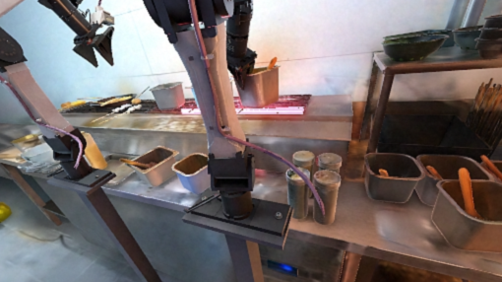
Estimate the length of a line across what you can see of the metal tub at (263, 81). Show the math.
Physical size ≈ 13.1 cm
Opposite edges: (238, 94), (278, 81)
Size in pixels = √((278 - 238)² + (94 - 81)²) = 42 px
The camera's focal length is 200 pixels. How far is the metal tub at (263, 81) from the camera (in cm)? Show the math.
Distance from the camera = focal length · physical size / size in pixels = 200 · 13.1 / 42 = 62.4 cm
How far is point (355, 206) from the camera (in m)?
0.615
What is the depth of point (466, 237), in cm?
43.8
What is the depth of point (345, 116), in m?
0.639
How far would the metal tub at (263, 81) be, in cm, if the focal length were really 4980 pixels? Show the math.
Distance from the camera = focal length · physical size / size in pixels = 4980 · 13.1 / 42 = 1553.3 cm
